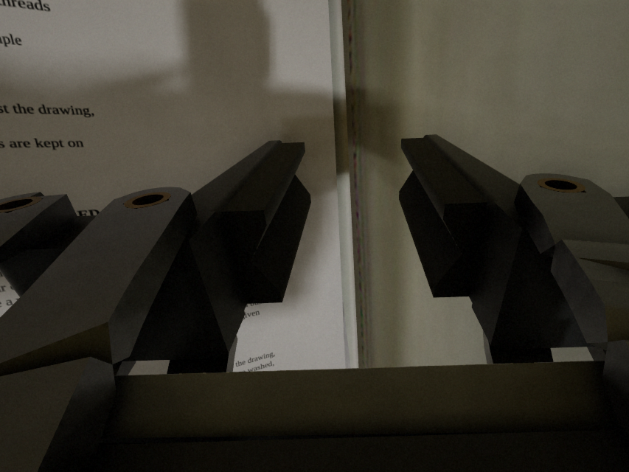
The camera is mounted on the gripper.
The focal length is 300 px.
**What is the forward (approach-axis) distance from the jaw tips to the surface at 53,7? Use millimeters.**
18 mm

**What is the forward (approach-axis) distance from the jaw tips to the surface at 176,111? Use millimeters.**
22 mm

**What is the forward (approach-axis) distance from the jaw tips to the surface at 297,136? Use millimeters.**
38 mm

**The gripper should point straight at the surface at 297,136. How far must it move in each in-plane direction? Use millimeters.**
Left: 25 mm, then up: 4 mm

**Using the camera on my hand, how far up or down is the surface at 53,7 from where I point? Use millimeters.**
Up: 48 mm

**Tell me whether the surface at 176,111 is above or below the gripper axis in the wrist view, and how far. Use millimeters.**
Up: 17 mm

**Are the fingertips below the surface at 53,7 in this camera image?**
Yes

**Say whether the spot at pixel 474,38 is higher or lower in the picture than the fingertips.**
Higher

